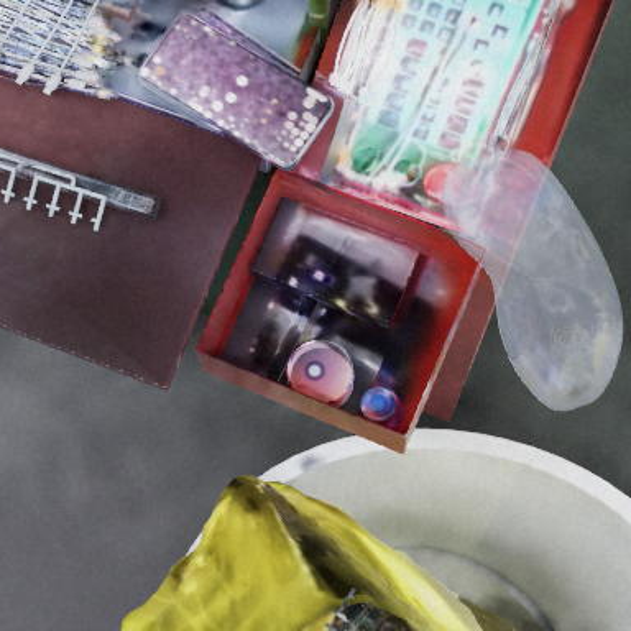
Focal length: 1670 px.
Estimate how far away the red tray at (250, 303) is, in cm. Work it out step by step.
True span ≈ 21.4 cm
Edge pixels: (233, 263), (446, 352)
Apparent span = √((446 − 233)² + (352 − 263)²) = 231 px
Depth = focal length × true span ÷ apparent span = 1670 × 21.4 ÷ 231 = 154.7 cm
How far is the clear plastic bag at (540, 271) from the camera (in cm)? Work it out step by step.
True span ≈ 23.1 cm
Edge pixels: (486, 152), (597, 397)
Apparent span = √((597 − 486)² + (397 − 152)²) = 269 px
Depth = focal length × true span ÷ apparent span = 1670 × 23.1 ÷ 269 = 143.4 cm
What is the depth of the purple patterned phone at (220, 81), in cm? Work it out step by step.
True span ≈ 16.6 cm
Edge pixels: (157, 43), (313, 138)
Apparent span = √((313 − 157)² + (138 − 43)²) = 183 px
Depth = focal length × true span ÷ apparent span = 1670 × 16.6 ÷ 183 = 151.5 cm
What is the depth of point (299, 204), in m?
1.552
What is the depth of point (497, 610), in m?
2.123
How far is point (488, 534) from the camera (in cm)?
199.5
